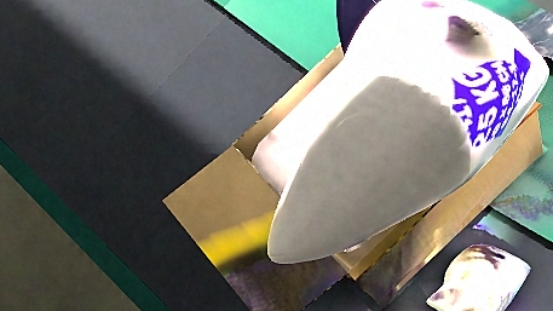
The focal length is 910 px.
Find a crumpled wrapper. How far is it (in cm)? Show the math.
Position in the image: (496, 271)
Endpoints: (446, 270), (504, 308)
Size in pixels = √((504 - 446)² + (308 - 270)²) = 69 px
True size ≈ 8.4 cm
Depth = focal length × true size / size in pixels = 910 × 8.4 / 69 = 110.8 cm
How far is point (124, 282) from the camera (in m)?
1.308
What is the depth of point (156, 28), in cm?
149.9
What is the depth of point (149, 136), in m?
1.407
